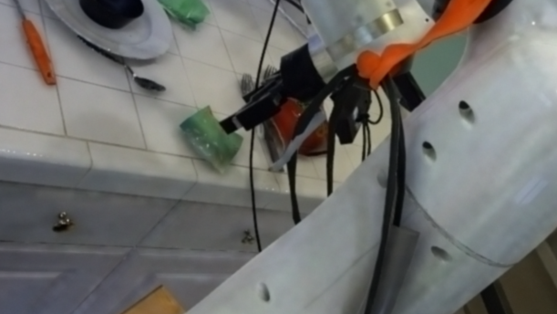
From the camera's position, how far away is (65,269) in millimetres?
1089

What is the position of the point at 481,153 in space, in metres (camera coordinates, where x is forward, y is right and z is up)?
(0.325, 0.104, 0.002)

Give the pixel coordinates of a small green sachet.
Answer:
(202, 126)

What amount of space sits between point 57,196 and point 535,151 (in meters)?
0.73

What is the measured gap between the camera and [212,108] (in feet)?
3.57

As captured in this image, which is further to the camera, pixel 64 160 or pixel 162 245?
pixel 162 245

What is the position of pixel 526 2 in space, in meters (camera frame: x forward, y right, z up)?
(0.339, 0.133, 0.083)

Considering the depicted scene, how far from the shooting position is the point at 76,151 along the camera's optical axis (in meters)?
0.86

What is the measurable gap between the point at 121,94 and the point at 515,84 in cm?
74.0

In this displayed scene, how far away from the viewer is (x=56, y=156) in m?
0.83

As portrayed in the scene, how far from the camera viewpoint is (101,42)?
983 millimetres

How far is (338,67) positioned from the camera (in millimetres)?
771

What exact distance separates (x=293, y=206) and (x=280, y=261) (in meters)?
0.05

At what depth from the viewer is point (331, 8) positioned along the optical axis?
0.73 m

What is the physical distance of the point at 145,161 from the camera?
0.92m

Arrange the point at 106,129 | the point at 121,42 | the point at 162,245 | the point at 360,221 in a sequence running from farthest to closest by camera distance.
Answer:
the point at 162,245 → the point at 121,42 → the point at 106,129 → the point at 360,221

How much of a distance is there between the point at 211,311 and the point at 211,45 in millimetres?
839
